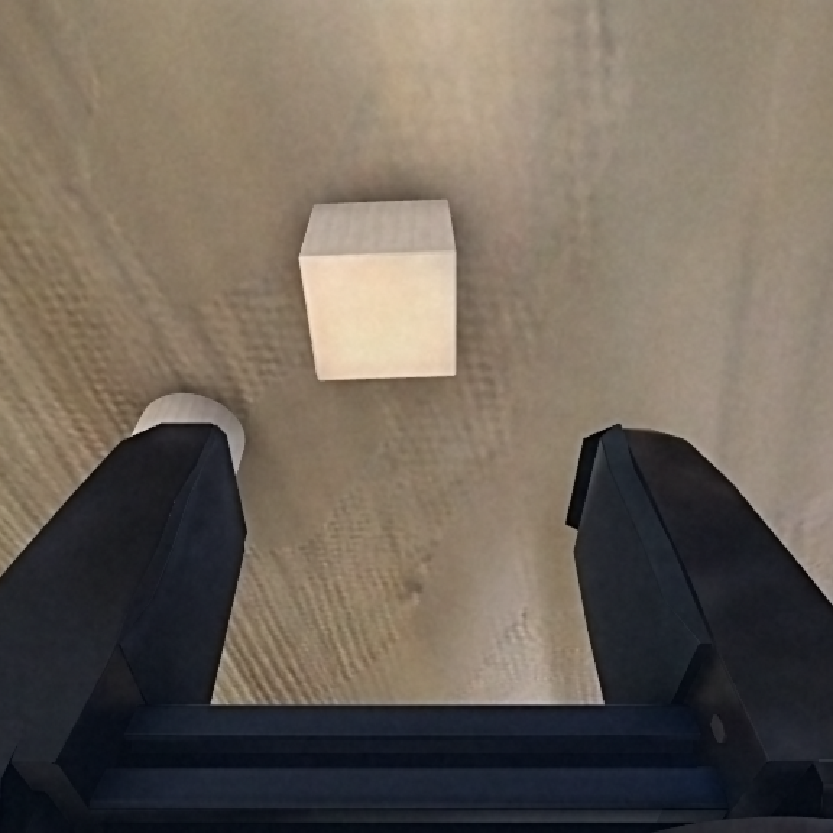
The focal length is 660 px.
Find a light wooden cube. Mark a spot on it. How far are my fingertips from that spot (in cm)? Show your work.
Where the fingertips would meet: pixel (408, 480), depth ≈ 9.8 cm
Light wooden cube: pixel (385, 262), depth ≈ 12.7 cm
Ahead = object depth - fingertip depth = 12.7 - 9.8 = 2.9 cm
Right of the fingertips ≈ -0.4 cm
Down from the fingertips ≈ -3.9 cm
Total distance = √(ahead² + right² + down²) = √(2.9² + (-0.4)² + (-3.9)²) = 4.9 cm
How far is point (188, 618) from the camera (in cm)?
7.4
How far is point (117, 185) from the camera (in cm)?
14.6
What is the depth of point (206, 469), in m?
0.081
